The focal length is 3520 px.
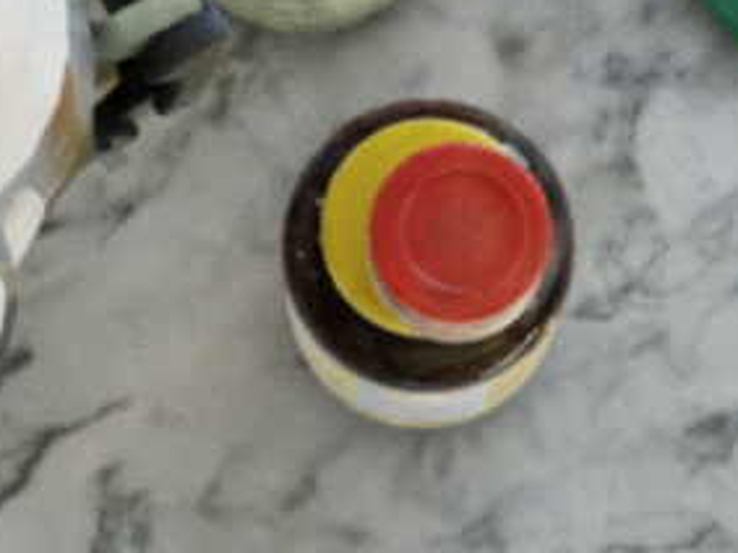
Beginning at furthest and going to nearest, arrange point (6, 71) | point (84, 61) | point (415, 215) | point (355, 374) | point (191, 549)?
point (191, 549)
point (355, 374)
point (415, 215)
point (84, 61)
point (6, 71)

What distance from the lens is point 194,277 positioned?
106.7 centimetres

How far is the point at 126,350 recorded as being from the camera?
1065 mm

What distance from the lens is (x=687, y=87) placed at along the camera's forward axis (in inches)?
42.30

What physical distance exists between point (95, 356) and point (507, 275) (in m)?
0.24

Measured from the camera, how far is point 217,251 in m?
1.07

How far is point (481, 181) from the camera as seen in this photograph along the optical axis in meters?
0.85

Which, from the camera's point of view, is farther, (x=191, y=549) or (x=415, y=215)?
(x=191, y=549)

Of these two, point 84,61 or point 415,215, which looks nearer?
point 84,61

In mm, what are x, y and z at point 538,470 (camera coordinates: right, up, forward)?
(51, -58, 1060)

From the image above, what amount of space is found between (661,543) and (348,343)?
0.544 ft

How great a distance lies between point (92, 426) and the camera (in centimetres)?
106.2

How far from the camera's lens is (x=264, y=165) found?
107.2cm

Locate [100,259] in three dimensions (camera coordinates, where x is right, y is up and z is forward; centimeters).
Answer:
(-8.2, 0.5, 106.8)

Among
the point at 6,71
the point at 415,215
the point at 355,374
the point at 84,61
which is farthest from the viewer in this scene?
the point at 355,374

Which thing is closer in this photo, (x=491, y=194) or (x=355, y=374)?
(x=491, y=194)

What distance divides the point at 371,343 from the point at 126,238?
6.26 inches

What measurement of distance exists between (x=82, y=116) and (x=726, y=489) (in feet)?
1.15

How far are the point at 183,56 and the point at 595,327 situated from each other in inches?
9.57

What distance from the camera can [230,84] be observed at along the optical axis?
107.5cm

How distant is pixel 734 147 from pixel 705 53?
0.03 meters

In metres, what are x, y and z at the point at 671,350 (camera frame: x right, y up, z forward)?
(0.091, -0.022, 1.064)

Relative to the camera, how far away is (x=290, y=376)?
106.3 cm
